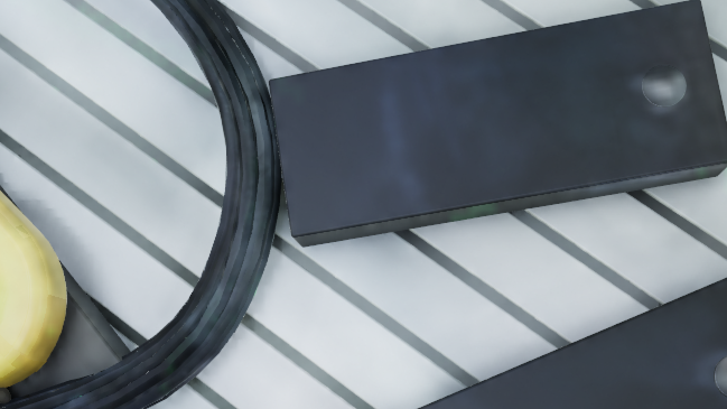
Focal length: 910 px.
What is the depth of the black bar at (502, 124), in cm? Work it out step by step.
True span ≈ 15.1 cm
Edges: (281, 165), (719, 85)
Span in the image = sqrt((719 - 281)^2 + (165 - 85)^2) = 445 px
Depth = focal length * true span / span in the image = 910 * 15.1 / 445 = 30.9 cm
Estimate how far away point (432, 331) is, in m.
0.327
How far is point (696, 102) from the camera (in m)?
0.305
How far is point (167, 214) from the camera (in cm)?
34.2
